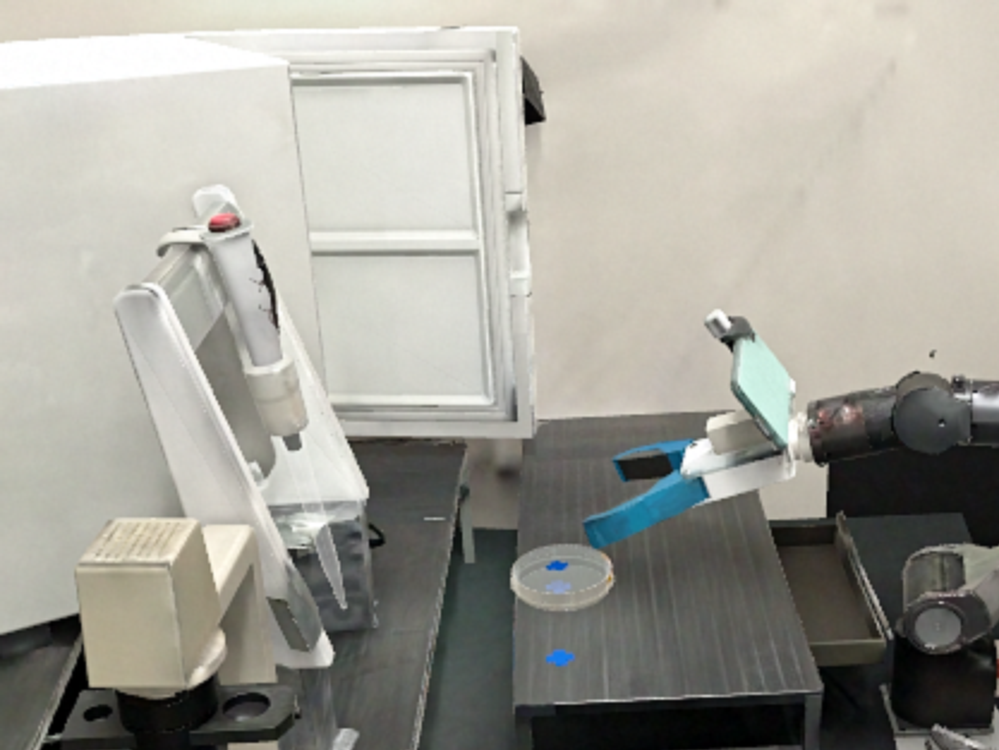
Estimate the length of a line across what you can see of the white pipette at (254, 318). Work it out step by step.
Actual size ≈ 14.8 cm
Edges: (197, 225), (304, 400)
Apparent size = sqrt((304 - 197)^2 + (400 - 225)^2) = 205 px
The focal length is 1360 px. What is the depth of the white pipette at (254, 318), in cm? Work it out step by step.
Depth = focal length * actual size / apparent size = 1360 * 14.8 / 205 = 98.2 cm
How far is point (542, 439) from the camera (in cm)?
155.9
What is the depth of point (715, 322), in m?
1.19
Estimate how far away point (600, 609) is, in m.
1.21
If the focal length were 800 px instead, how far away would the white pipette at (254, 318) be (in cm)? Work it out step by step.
Depth = focal length * actual size / apparent size = 800 * 14.8 / 205 = 57.8 cm
